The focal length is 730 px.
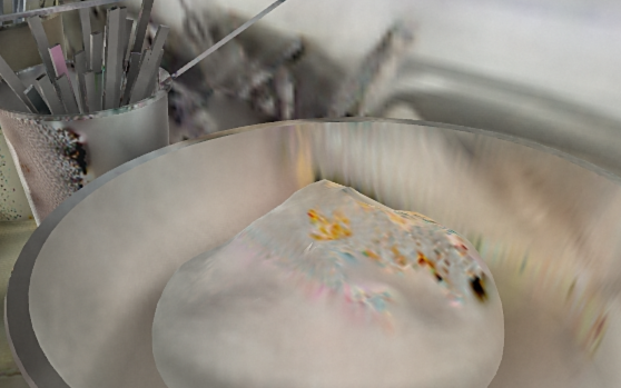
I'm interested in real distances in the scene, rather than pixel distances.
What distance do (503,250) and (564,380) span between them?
0.07 meters

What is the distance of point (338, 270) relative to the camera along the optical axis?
0.750 ft

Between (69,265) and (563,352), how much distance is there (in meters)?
0.19

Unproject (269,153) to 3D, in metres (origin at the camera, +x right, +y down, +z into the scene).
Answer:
(-0.018, -0.017, 0.333)

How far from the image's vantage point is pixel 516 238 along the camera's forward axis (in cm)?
31.6

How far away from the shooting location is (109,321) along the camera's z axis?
273 mm

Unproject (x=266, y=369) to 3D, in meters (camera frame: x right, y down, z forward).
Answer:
(-0.013, 0.054, 0.221)

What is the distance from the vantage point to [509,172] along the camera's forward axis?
0.32 meters

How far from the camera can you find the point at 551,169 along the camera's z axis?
303 mm

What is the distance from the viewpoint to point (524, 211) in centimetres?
31.3

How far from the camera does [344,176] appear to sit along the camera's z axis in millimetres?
342

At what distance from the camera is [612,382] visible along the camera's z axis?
255 mm

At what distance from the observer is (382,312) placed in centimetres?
22.2

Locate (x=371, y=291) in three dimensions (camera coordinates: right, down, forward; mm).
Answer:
(19, 31, 229)
